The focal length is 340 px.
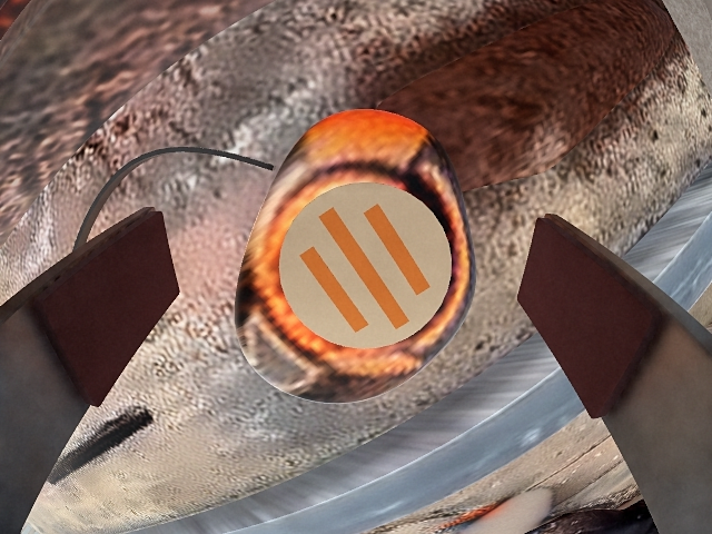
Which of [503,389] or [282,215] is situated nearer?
[282,215]

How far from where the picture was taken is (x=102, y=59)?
0.224 feet

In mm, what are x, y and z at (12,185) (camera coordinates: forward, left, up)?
(85, 143, 34)

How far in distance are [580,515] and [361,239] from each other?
0.931ft

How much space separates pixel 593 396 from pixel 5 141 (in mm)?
172

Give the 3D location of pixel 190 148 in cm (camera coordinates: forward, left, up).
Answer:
(9.0, 5.0, 3.6)

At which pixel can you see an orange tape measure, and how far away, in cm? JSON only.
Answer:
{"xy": [350, 300], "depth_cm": 8.2}

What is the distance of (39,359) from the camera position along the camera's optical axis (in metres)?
0.035

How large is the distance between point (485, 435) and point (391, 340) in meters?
0.068

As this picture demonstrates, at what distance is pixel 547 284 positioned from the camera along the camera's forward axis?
0.218 feet

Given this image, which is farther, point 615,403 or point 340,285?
point 340,285

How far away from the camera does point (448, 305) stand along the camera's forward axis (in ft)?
0.277

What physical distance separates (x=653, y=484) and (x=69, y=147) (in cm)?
19.7

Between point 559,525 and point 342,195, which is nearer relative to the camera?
point 342,195

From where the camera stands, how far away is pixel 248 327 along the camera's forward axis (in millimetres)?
87

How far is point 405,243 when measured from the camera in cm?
7.8

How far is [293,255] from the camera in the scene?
79 millimetres

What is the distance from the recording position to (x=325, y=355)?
88 mm
